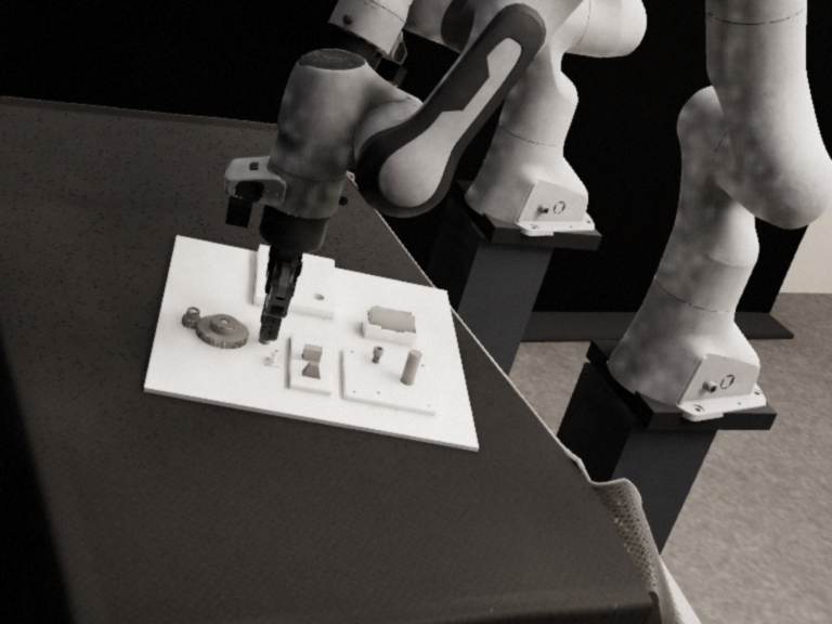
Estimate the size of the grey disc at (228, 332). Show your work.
True size ≈ 6.2 cm
Endpoints: (196, 326), (247, 336)
Size in pixels = √((247 - 196)² + (336 - 326)²) = 52 px
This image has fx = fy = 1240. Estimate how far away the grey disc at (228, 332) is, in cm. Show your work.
Depth = focal length · true size / size in pixels = 1240 · 6.2 / 52 = 147.8 cm
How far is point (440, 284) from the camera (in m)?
2.100
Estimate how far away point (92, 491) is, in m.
1.187
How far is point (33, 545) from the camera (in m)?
1.174
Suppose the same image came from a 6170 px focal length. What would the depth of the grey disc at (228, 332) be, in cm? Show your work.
Depth = focal length · true size / size in pixels = 6170 · 6.2 / 52 = 735.7 cm
